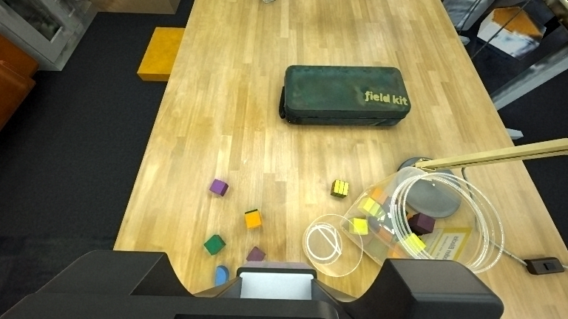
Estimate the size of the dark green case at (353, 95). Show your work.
True span ≈ 29.7 cm
Edge pixels: (281, 95), (408, 96)
Span in the image = √((408 − 281)² + (96 − 95)²) = 127 px
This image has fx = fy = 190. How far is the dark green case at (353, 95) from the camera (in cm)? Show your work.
Depth = focal length × true span ÷ span in the image = 190 × 29.7 ÷ 127 = 44.4 cm
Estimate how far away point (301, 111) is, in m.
0.434
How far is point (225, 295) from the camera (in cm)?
9.3
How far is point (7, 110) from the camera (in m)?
1.127
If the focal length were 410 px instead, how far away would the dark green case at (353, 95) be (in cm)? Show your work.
Depth = focal length × true span ÷ span in the image = 410 × 29.7 ÷ 127 = 95.9 cm
